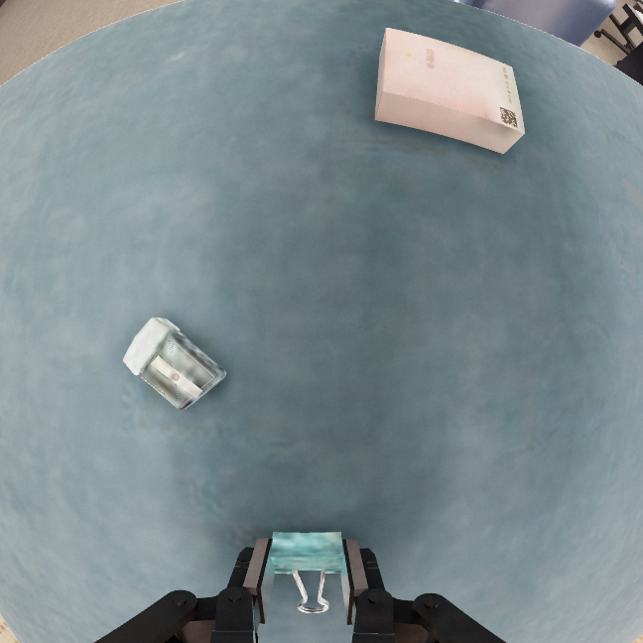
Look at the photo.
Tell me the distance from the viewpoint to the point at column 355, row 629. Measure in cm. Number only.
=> 6.6
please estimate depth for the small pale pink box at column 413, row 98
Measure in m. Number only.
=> 0.117
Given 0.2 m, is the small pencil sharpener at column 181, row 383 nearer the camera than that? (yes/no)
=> Yes
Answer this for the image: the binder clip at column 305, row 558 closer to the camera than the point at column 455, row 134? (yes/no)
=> Yes
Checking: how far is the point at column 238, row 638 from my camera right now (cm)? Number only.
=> 5.6
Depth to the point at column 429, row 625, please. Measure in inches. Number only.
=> 2.5
